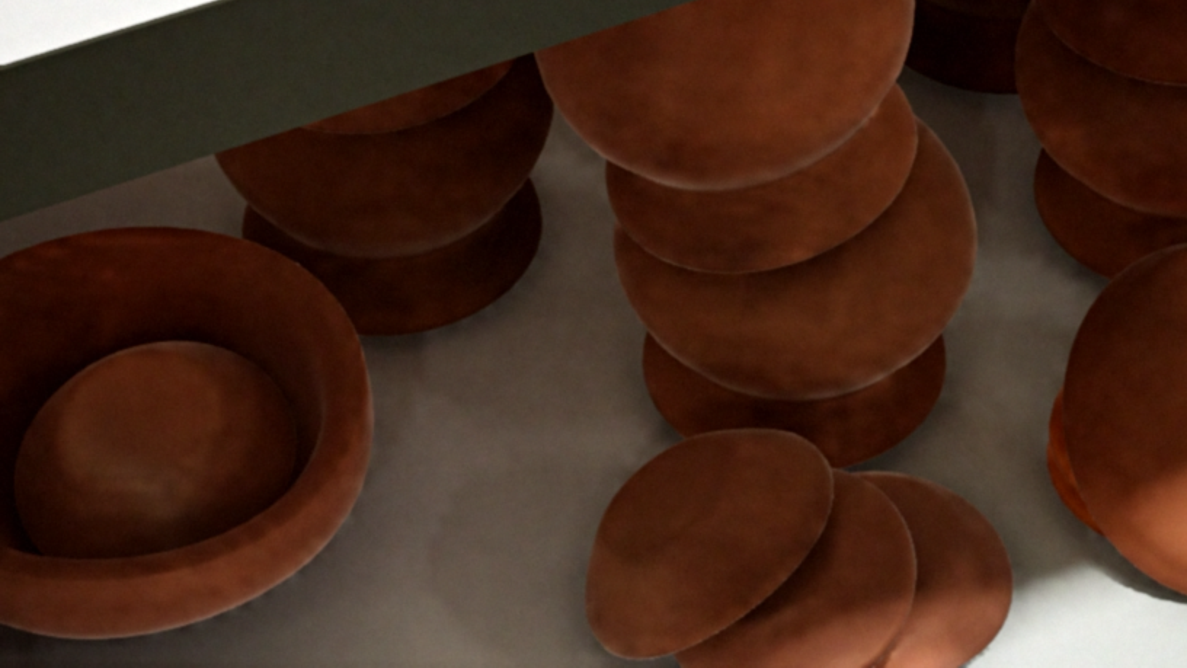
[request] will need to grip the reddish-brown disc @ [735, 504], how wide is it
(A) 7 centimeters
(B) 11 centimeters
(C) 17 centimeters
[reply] A
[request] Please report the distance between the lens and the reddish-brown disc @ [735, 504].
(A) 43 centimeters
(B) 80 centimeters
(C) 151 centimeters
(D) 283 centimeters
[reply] B
